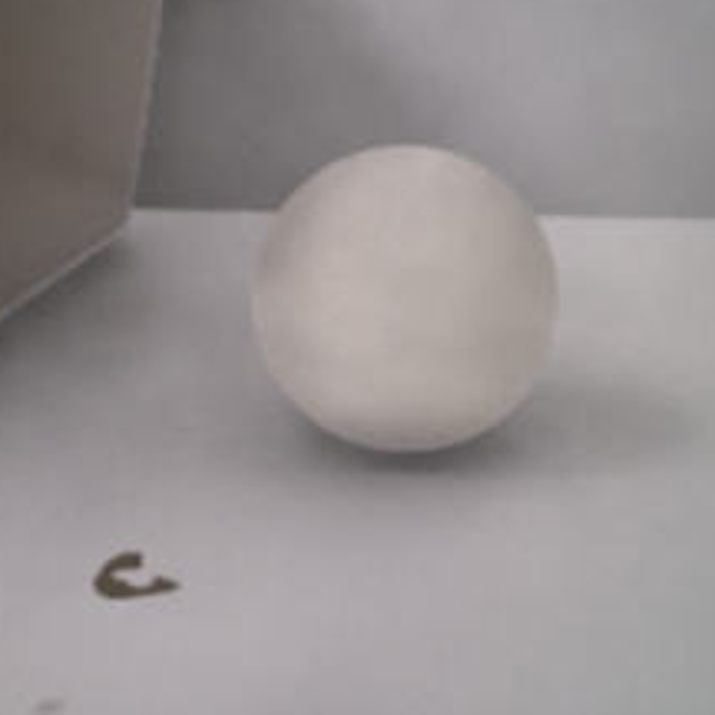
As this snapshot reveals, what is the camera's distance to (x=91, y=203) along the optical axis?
0.245 metres

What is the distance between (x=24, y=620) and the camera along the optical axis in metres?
0.115

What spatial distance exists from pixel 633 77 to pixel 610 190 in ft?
0.100

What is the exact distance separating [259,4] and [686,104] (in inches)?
4.58

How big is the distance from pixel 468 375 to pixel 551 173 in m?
0.186

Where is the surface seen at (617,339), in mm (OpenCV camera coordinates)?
(45, -4, 205)

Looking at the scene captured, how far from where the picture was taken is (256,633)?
11.4 centimetres

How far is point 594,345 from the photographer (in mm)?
201

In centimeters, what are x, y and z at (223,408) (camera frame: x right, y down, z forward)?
(-2.0, 0.7, 17.1)

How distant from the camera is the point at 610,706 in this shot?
10.5 centimetres

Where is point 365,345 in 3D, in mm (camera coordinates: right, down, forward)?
(1, -2, 136)

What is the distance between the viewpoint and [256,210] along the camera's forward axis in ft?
1.062

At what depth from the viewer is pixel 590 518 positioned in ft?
0.456

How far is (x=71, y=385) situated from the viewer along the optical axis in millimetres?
180

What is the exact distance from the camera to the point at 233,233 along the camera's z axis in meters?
0.289
